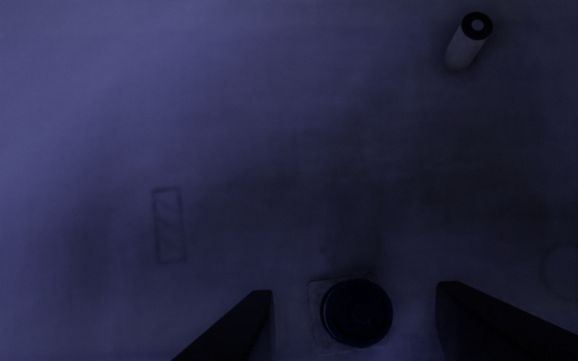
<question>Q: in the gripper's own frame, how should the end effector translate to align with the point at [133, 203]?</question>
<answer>Left 5.4 centimetres, then up 1.1 centimetres</answer>
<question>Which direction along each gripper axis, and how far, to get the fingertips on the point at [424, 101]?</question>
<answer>Right 2.4 centimetres, then up 3.6 centimetres, then forward 4.8 centimetres</answer>
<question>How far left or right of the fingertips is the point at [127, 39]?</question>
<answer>Left 5.9 centimetres</answer>
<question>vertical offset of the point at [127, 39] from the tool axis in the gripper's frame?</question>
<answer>Up 5.2 centimetres</answer>
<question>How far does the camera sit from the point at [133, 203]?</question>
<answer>13.9 centimetres</answer>
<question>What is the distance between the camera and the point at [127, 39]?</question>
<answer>15.0 centimetres</answer>
